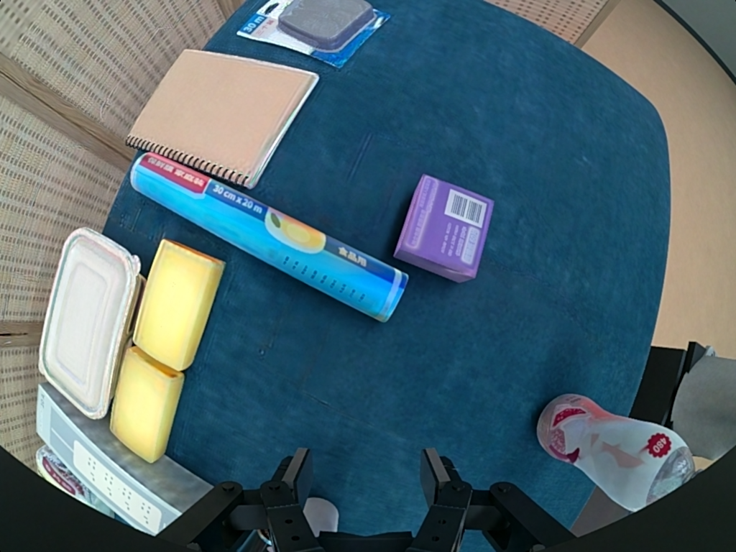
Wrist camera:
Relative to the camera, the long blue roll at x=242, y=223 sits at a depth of 0.247 metres.
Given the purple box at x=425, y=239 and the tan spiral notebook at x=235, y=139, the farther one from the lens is the tan spiral notebook.
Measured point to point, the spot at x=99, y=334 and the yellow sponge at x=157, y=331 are 0.065 metres apart.
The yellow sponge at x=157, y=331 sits 0.246 metres from the camera.
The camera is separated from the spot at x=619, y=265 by 0.299 metres.
